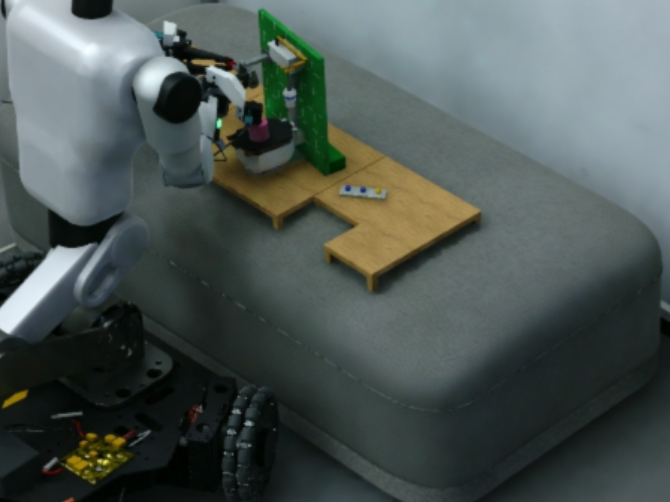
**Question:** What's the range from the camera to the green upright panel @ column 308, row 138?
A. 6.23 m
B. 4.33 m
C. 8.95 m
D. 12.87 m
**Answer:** B

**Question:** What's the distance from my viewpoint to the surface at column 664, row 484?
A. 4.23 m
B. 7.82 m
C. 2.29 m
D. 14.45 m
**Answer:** A

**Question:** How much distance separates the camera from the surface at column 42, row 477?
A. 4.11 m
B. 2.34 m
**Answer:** A

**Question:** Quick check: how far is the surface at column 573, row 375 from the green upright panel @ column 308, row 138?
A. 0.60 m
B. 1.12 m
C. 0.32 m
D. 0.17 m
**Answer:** A

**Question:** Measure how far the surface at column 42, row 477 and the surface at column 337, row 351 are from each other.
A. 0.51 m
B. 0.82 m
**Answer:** A

